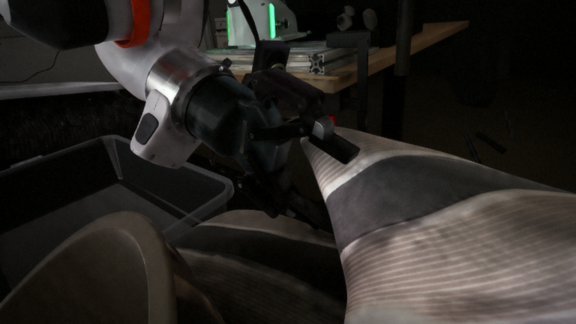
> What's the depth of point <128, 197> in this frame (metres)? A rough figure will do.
~0.80 metres
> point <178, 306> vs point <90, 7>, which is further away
Point <90, 7>
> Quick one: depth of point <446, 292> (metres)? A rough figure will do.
~0.17 metres
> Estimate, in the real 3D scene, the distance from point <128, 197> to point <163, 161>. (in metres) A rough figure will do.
~0.57 metres
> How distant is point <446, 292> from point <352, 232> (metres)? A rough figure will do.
~0.08 metres
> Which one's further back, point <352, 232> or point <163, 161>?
Point <163, 161>
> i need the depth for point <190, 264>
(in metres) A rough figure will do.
~0.34 metres
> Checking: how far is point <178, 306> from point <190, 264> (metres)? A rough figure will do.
~0.24 metres
